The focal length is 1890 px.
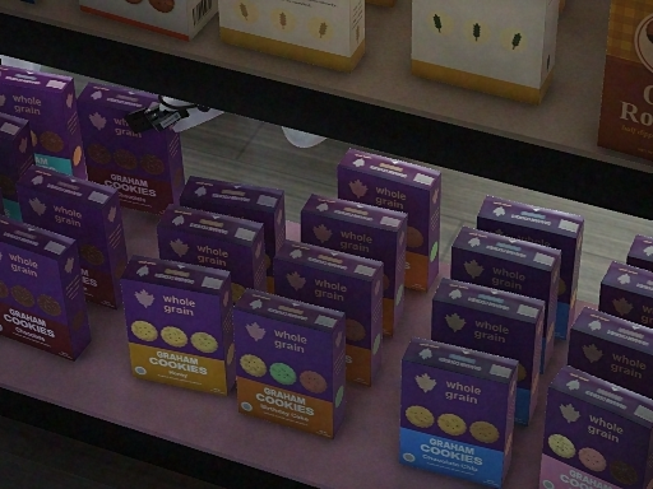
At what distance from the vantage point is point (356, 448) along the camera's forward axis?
2.471m

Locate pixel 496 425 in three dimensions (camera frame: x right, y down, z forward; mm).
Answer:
(211, 225, 2342)

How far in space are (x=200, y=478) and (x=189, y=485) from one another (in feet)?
0.093

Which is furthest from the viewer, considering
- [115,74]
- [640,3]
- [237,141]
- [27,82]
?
[237,141]

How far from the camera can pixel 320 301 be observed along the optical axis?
2481 millimetres

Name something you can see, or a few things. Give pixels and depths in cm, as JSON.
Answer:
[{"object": "purple box", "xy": [171, 344], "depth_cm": 250.9}]

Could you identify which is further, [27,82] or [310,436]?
[27,82]

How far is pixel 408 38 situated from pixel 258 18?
0.168 metres

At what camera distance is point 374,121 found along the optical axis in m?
1.992

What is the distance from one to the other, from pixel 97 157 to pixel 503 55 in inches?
38.29

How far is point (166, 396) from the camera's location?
2.547 metres

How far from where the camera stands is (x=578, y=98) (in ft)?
6.445

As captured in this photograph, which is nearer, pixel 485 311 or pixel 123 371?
pixel 485 311

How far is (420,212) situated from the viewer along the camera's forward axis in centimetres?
259.2

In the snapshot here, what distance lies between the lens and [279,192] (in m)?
2.565

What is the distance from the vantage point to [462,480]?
242.7cm

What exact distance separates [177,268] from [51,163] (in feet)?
1.492

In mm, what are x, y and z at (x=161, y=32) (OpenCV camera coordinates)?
(-180, -231, 2061)
